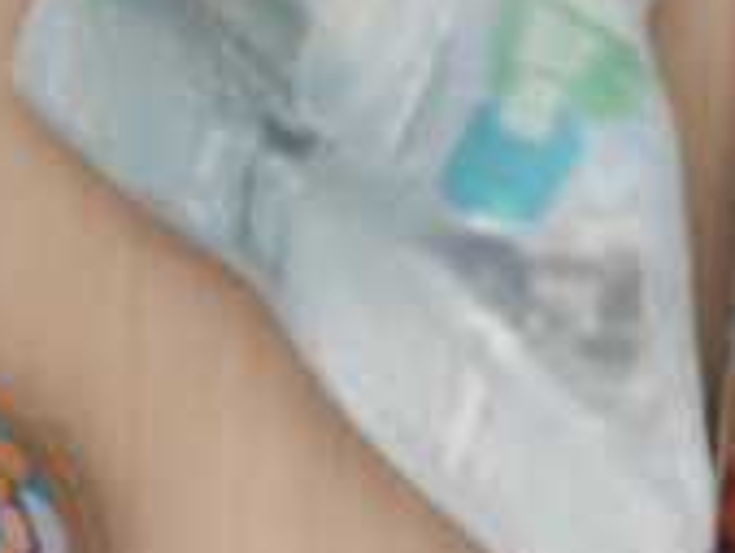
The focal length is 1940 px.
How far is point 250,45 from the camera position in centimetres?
27.5

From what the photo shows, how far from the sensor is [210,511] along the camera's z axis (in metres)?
0.316

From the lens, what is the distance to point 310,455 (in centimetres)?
31.1

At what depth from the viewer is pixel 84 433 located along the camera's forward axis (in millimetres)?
321

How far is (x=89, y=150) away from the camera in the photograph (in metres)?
0.303

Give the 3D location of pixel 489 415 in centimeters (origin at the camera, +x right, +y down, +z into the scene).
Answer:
(1.7, 1.9, 26.4)

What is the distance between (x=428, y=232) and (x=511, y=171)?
14mm

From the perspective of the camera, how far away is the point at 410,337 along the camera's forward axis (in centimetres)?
26.9

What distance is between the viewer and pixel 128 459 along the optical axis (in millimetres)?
319

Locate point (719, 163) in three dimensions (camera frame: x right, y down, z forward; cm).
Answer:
(5.3, -1.7, 28.9)

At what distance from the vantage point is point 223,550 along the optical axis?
1.037ft

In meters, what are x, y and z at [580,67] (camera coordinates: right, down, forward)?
(0.029, -0.028, 0.259)

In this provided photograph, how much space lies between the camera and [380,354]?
0.272 meters
